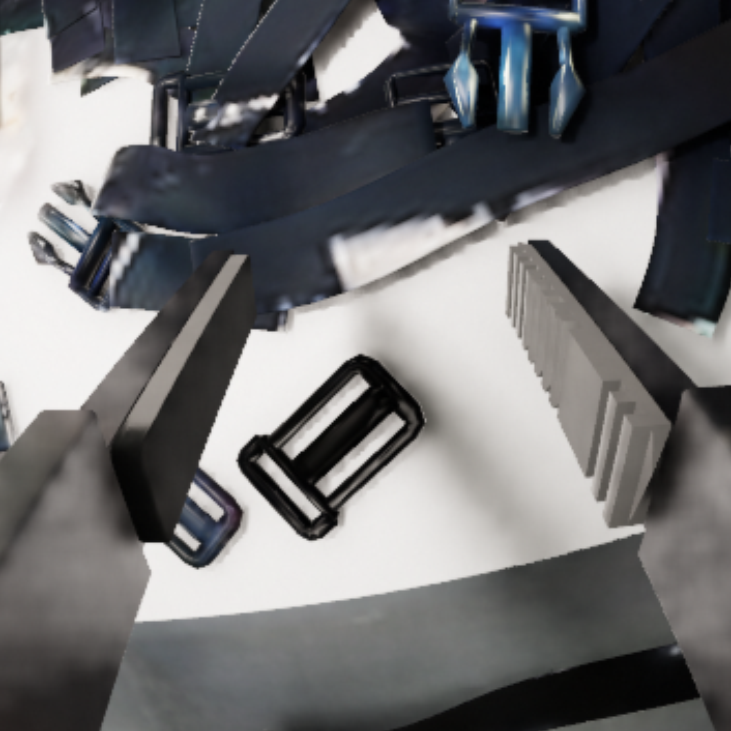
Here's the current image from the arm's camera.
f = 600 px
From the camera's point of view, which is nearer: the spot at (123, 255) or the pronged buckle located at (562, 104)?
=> the pronged buckle located at (562, 104)
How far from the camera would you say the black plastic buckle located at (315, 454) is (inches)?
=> approximately 5.5 in
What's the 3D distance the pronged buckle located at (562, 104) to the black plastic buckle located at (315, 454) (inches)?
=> approximately 3.7 in
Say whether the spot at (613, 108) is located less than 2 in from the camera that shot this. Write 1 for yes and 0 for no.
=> 0
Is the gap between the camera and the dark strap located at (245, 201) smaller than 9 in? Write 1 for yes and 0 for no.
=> 1
